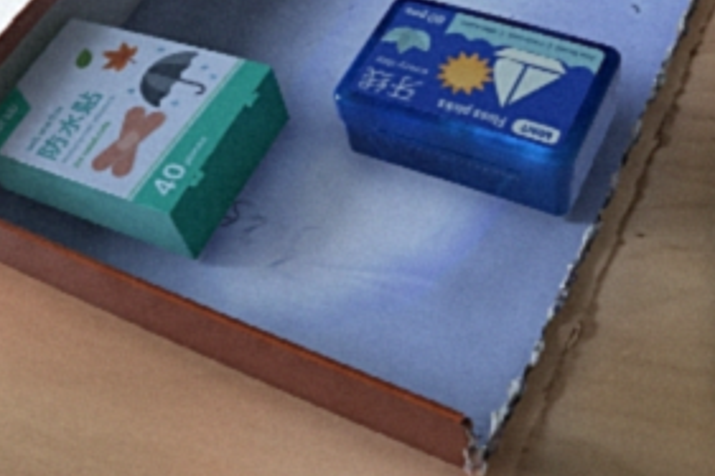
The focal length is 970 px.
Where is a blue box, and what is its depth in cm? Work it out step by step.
Pixel: (553, 103)
Edges: (353, 58), (602, 137)
Size in pixels = sqrt((602 - 353)^2 + (137 - 58)^2) = 261 px
Real size ≈ 8.7 cm
Distance = focal length * real size / size in pixels = 970 * 8.7 / 261 = 32.3 cm
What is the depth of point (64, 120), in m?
0.332
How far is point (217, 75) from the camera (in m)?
0.329
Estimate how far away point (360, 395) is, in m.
0.259
